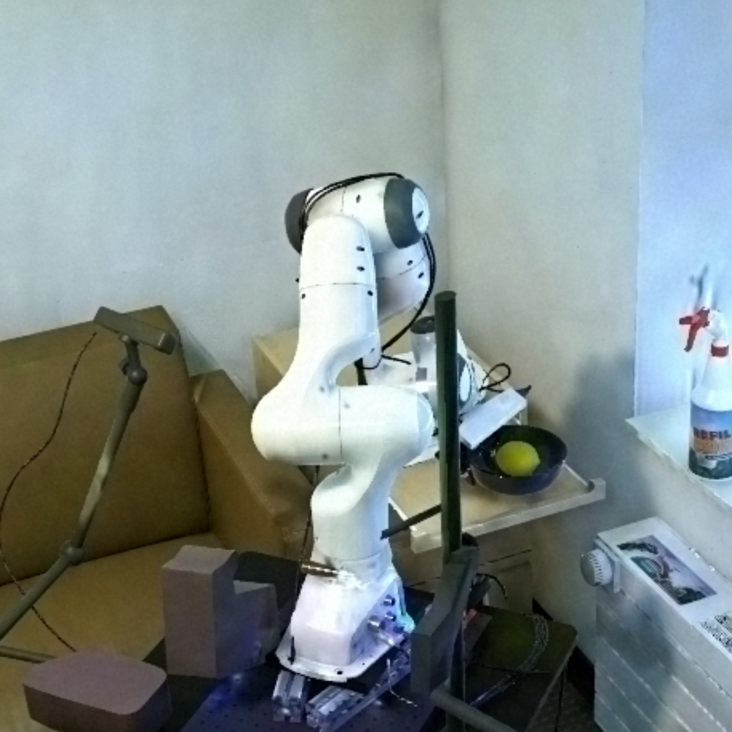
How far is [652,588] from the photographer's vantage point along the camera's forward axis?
2647 mm

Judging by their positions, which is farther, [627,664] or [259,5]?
[259,5]

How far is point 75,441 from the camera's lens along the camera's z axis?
3071mm

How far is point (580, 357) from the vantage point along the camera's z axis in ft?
9.777

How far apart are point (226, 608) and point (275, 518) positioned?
2.132 feet

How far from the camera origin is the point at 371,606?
7.176ft

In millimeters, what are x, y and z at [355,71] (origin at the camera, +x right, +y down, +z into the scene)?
(-22, -627, 3198)

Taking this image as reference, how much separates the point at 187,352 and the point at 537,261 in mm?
805

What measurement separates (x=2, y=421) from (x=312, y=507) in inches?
41.79

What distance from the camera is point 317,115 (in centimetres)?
320.6

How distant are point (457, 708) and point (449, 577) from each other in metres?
0.157

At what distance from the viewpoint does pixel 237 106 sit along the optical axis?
3124mm

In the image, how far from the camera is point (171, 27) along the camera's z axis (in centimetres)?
300.0

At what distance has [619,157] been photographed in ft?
8.749

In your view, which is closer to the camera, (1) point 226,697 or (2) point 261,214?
(1) point 226,697

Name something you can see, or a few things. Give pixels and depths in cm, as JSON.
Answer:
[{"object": "yellow lemon", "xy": [520, 456], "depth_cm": 277.3}, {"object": "rounded block", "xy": [120, 715], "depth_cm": 208.9}, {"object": "angular block", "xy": [200, 616], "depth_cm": 211.2}, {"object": "spray bottle", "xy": [721, 433], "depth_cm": 257.3}]

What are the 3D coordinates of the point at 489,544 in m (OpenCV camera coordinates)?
(0.253, 0.364, 3.097)

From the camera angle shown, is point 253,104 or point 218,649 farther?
point 253,104
